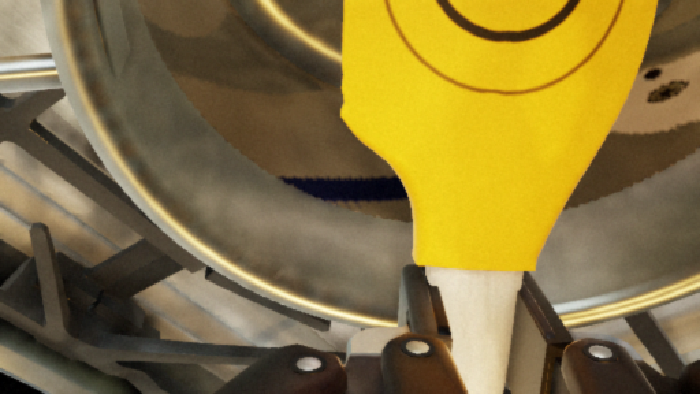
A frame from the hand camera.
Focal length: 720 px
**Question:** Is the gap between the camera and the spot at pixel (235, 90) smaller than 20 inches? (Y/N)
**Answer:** Y

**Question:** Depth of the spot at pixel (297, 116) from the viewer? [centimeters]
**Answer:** 22.4 centimeters

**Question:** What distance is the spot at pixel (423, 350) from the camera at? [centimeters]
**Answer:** 12.0 centimeters

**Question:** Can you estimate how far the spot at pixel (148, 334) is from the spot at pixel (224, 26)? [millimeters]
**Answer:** 251 millimeters

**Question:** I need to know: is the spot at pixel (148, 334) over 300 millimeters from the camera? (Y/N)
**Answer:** Y

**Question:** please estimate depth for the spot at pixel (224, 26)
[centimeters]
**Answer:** 21.6 centimeters

